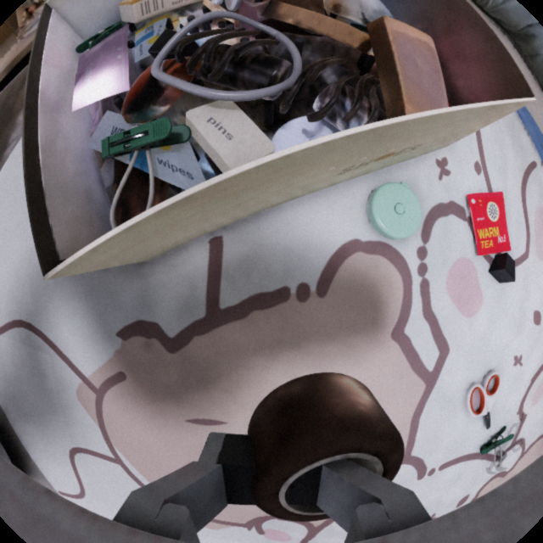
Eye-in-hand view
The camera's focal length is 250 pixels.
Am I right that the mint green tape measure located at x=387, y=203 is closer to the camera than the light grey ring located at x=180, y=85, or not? nope
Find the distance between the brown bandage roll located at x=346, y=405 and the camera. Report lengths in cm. 5.7 cm
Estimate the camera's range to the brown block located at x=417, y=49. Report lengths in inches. 3.9 in
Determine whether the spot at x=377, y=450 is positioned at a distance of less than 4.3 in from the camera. yep
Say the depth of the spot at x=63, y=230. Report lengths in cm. 9.9 cm
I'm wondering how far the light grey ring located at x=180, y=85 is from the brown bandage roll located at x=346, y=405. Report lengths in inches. 6.2 in
